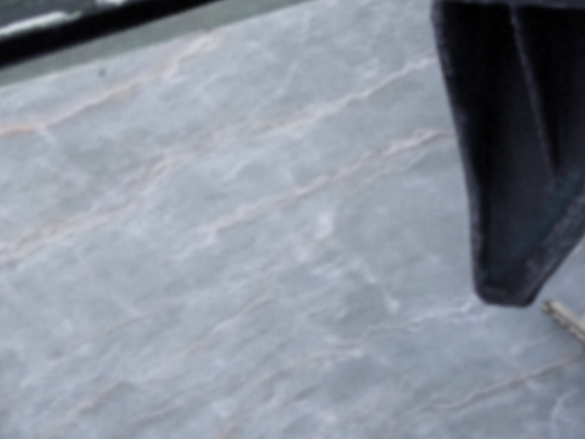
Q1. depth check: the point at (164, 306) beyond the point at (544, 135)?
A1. Yes

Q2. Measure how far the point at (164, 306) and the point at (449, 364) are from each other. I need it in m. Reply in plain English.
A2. The distance is about 0.08 m.

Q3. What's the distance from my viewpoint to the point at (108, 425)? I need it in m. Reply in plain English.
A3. Approximately 1.75 m.

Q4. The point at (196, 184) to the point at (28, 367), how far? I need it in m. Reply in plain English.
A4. Roughly 0.08 m.

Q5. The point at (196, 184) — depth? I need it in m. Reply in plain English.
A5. 1.81 m or so.

